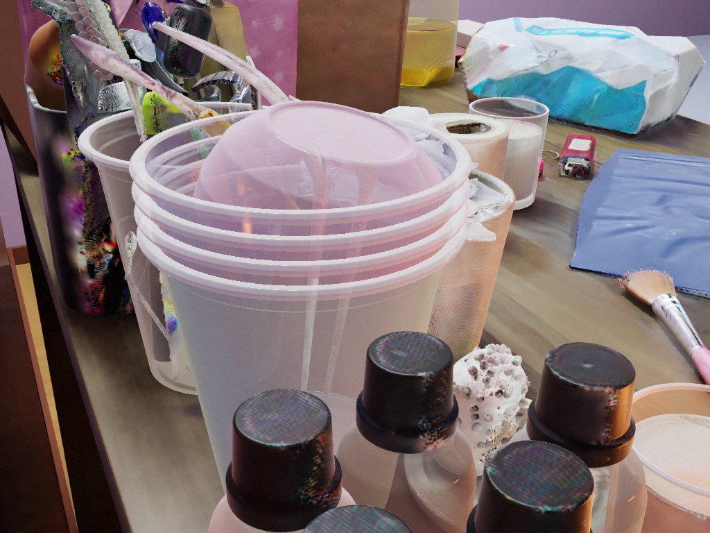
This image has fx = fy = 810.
the soft plastic pack at (514, 51) depth from viewpoint (millimetres) = 740
the spot at (681, 52) depth estimate (millimetres) = 695
camera depth of the spot at (478, 243) (millimetres) = 322
the spot at (85, 293) depth beyond the spot at (259, 496) (millimetres) = 239
the spot at (207, 63) or the spot at (0, 66) farther away = spot at (0, 66)
depth of the spot at (410, 75) (millimetres) = 846
the soft plastic pack at (514, 51) ↔ the spot at (207, 63) distance (millimetres) = 402
